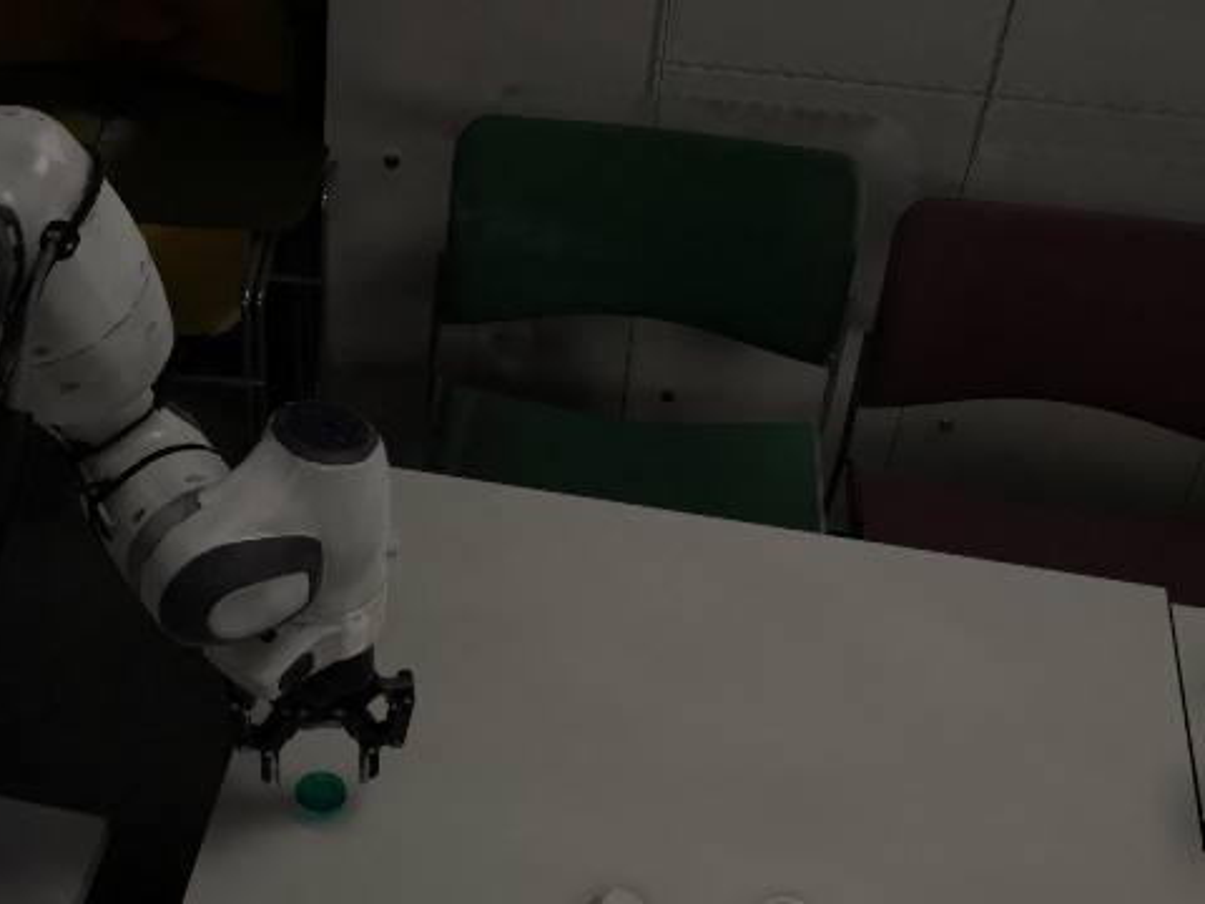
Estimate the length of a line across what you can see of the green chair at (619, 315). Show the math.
Physical size ≈ 48.3 cm
Edges: (434, 291), (842, 344)
Apparent size = sqrt((842 - 434)^2 + (344 - 291)^2) = 411 px
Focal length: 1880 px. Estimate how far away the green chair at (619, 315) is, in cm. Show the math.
Distance from the camera = focal length * physical size / apparent size = 1880 * 48.3 / 411 = 220.9 cm
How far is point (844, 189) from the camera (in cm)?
210.4
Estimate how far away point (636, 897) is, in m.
1.378
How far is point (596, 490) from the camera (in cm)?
215.8
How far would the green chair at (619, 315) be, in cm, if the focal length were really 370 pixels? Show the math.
Distance from the camera = focal length * physical size / apparent size = 370 * 48.3 / 411 = 43.5 cm
